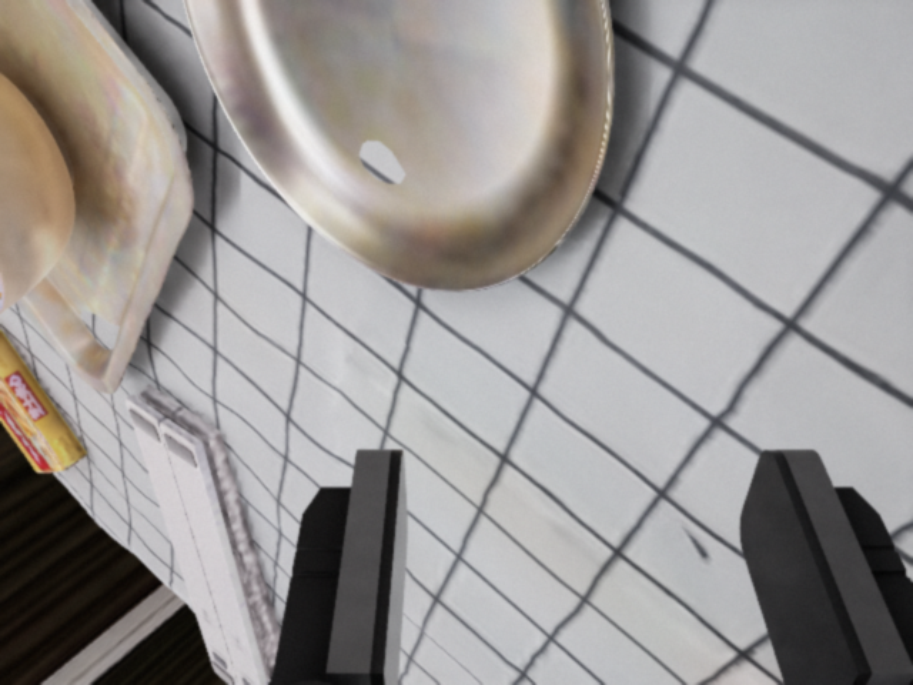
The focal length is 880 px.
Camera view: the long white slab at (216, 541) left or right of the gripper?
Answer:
Looks like left.
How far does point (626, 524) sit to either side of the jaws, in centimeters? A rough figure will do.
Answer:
That's 3 cm right.
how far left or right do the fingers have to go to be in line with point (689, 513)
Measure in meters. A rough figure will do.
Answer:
0.05 m right, roughly.
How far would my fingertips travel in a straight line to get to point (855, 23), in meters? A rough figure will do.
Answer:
0.10 m away.
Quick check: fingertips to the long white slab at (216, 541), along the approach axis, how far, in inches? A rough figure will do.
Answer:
Around 8 in to go.
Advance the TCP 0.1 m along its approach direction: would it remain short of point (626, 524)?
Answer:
no
